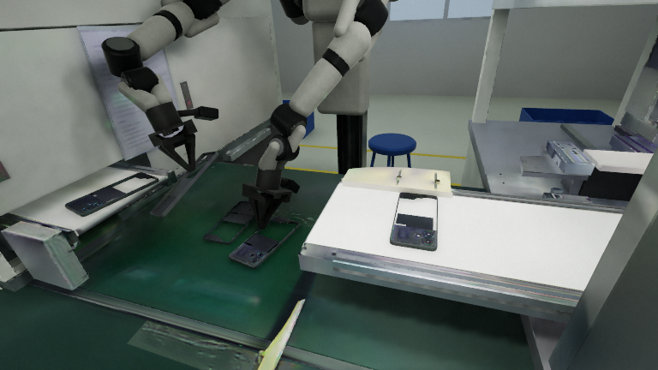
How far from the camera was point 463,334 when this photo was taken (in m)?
0.475

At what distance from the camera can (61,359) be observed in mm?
468

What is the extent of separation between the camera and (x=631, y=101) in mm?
570

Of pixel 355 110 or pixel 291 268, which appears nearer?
pixel 291 268

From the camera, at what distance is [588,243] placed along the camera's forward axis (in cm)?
49.2

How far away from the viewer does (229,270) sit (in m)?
0.620

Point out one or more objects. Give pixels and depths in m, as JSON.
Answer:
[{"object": "stool", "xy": [405, 145], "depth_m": 1.940}, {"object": "long white flat platform", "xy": [361, 221], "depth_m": 0.573}, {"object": "cream slotted guide plate", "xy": [410, 182], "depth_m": 0.667}]

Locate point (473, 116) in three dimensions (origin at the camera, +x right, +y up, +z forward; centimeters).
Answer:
(60.6, 28.6, 128.0)

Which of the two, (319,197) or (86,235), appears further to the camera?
(319,197)

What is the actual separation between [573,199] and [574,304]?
298mm

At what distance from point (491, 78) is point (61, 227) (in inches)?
54.30

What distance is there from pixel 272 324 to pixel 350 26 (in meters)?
0.578

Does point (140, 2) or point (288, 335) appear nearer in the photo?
point (288, 335)

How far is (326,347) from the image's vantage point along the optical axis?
1.530 feet

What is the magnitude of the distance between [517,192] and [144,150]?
0.982 meters

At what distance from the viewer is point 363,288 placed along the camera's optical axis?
564 mm

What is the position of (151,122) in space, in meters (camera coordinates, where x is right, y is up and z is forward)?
(-0.356, 0.126, 0.610)

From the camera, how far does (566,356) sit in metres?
0.364
